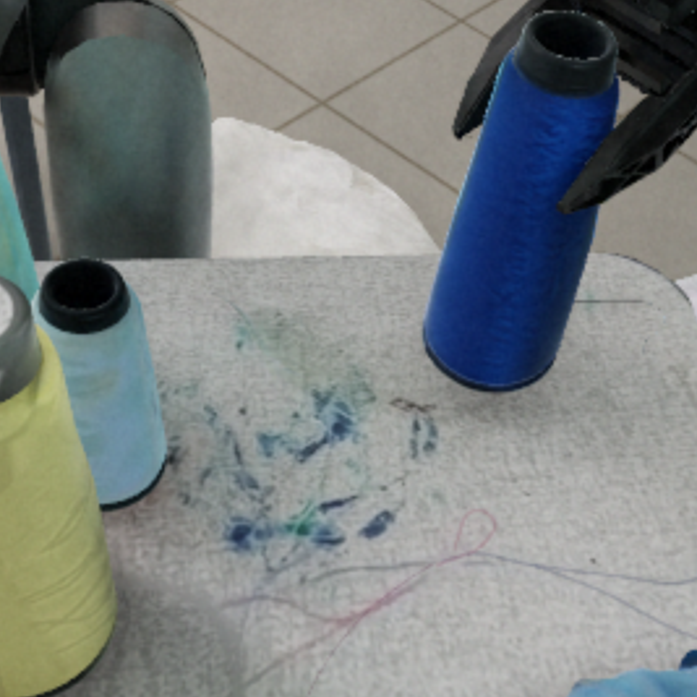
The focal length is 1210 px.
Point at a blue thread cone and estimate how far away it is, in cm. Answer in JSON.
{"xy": [539, 95], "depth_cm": 43.2}
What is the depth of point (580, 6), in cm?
48.0
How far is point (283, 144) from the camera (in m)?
1.539
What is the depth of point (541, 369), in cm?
53.7
